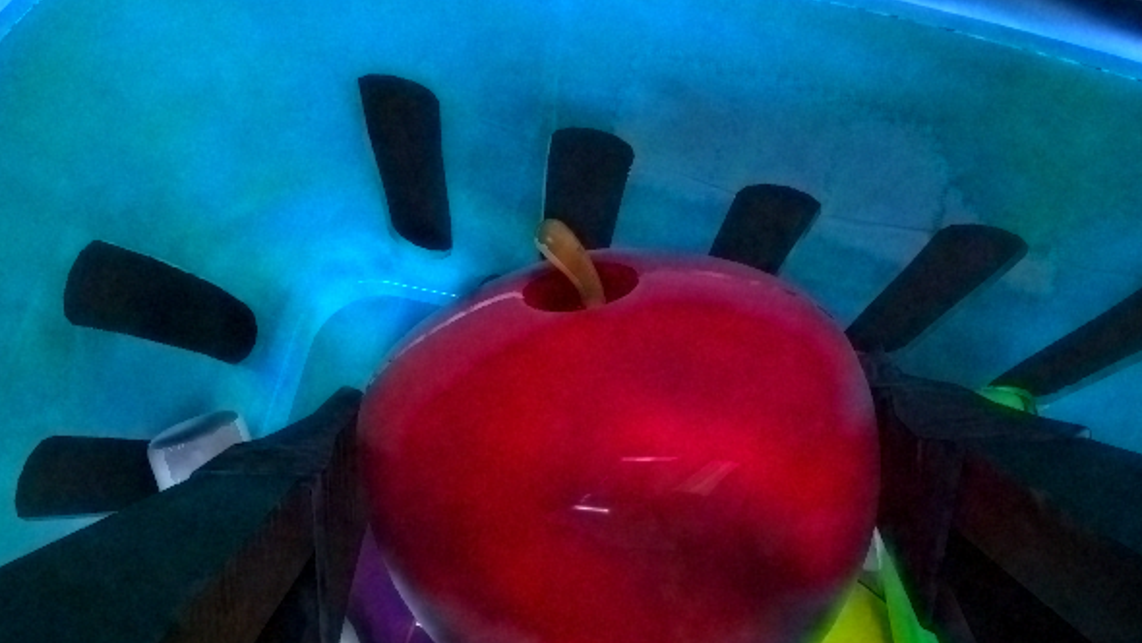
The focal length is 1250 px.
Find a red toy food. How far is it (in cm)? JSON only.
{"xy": [635, 514], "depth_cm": 11.1}
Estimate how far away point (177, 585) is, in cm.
9.4
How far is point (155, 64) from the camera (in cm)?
18.5
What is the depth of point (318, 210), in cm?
25.1
